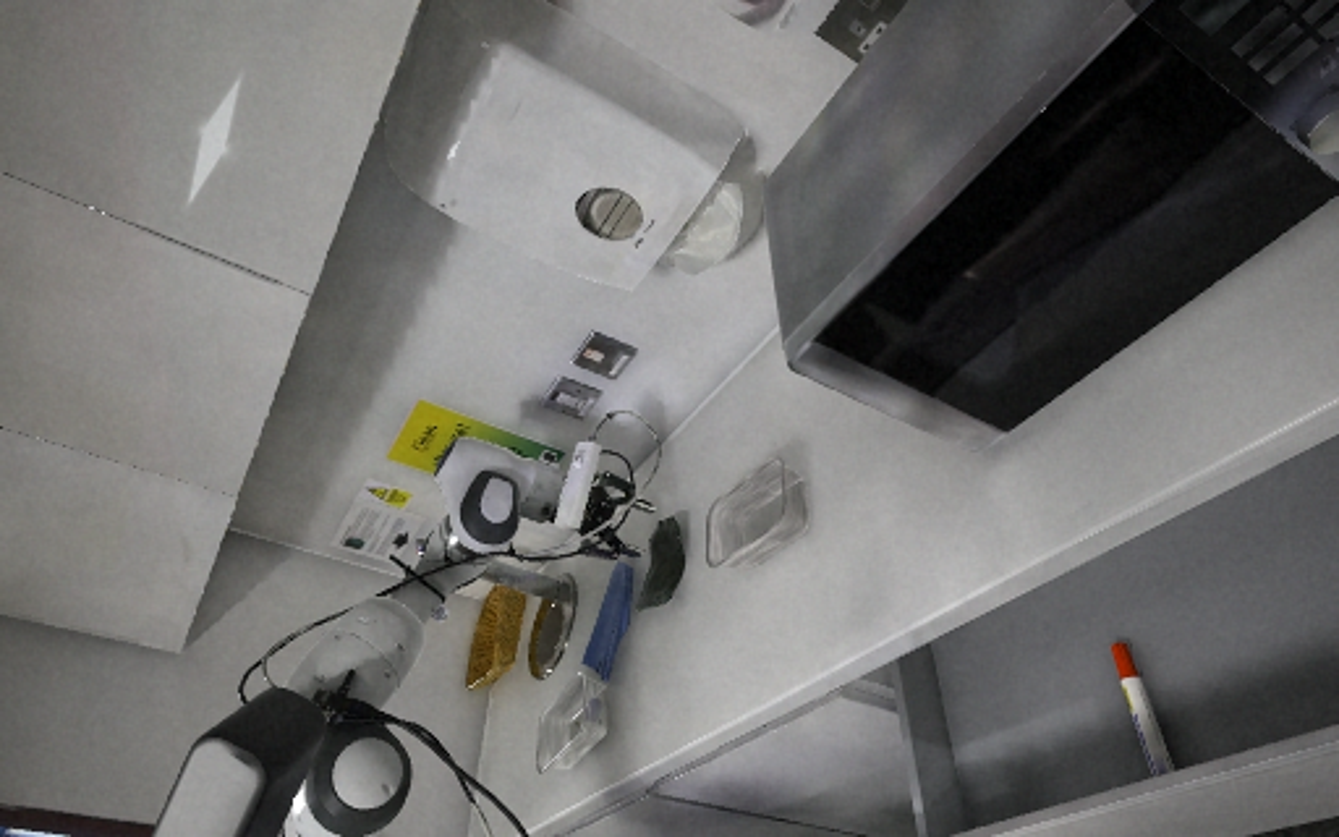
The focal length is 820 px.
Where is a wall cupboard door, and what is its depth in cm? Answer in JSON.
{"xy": [108, 555], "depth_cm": 131.4}
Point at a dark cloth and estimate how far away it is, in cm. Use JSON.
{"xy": [670, 540], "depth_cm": 133.2}
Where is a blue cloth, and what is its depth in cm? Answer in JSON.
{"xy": [615, 602], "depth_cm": 141.9}
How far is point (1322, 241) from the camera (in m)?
0.612
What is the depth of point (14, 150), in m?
0.760
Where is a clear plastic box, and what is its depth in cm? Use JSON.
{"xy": [770, 516], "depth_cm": 112.9}
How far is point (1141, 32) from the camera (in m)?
0.510
